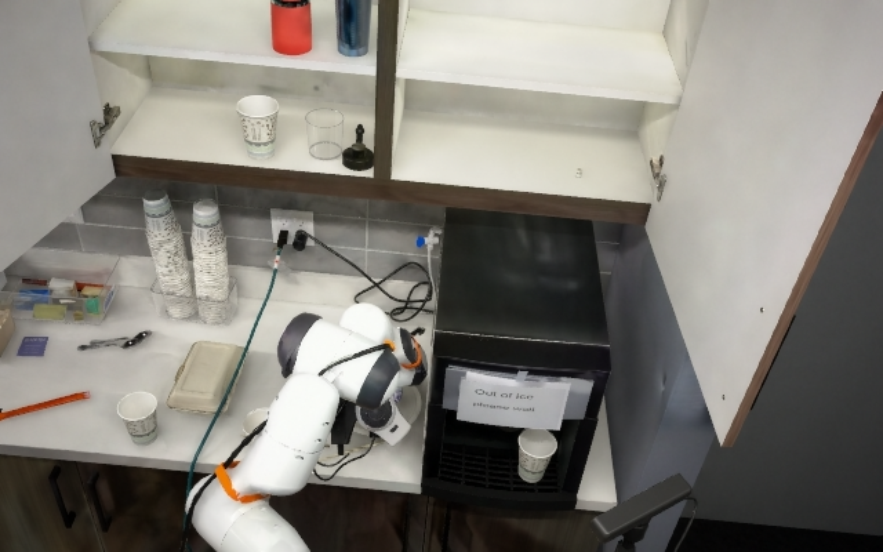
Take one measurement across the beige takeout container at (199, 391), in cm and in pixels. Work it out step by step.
Real size ≈ 20.6 cm
Edge pixels: (188, 413), (218, 342)
Apparent size = √((218 - 188)² + (413 - 342)²) = 77 px
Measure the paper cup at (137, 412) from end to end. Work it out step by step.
Real size ≈ 12.9 cm
Edge pixels: (137, 391), (137, 445)
Apparent size = 445 - 391 = 54 px
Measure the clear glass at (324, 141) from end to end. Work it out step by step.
Real size ≈ 11.3 cm
Edge pixels: (324, 109), (324, 159)
Apparent size = 159 - 109 = 50 px
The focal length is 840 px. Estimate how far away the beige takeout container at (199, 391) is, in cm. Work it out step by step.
Depth = focal length × real size / apparent size = 840 × 20.6 / 77 = 224.7 cm
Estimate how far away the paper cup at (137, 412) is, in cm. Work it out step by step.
Depth = focal length × real size / apparent size = 840 × 12.9 / 54 = 200.7 cm
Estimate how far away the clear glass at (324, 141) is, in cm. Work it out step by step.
Depth = focal length × real size / apparent size = 840 × 11.3 / 50 = 189.8 cm
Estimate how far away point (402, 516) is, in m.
2.117
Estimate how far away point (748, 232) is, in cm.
129.9
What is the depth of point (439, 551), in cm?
220.4
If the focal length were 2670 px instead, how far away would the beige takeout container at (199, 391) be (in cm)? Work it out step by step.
Depth = focal length × real size / apparent size = 2670 × 20.6 / 77 = 714.3 cm
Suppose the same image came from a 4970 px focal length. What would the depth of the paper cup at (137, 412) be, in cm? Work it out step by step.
Depth = focal length × real size / apparent size = 4970 × 12.9 / 54 = 1187.3 cm
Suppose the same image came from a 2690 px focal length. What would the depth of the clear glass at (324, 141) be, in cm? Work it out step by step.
Depth = focal length × real size / apparent size = 2690 × 11.3 / 50 = 607.9 cm
